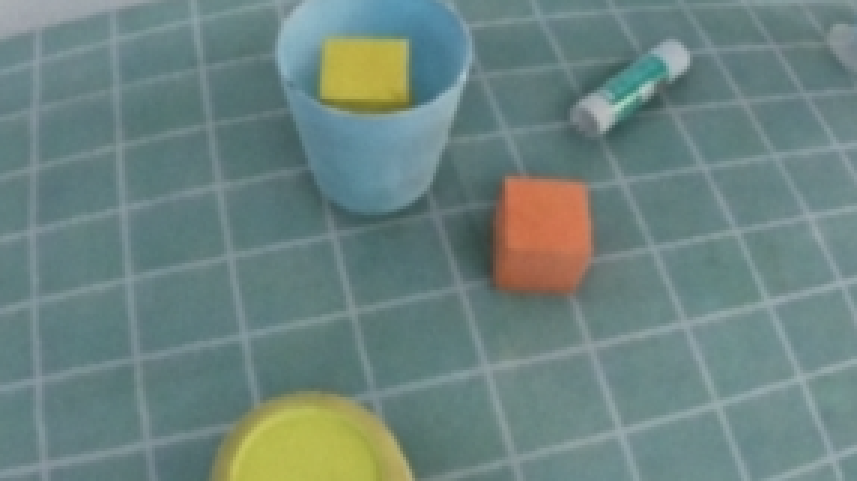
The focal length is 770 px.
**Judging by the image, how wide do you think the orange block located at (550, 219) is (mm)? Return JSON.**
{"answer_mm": 41}

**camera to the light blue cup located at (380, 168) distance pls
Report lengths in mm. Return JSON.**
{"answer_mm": 301}

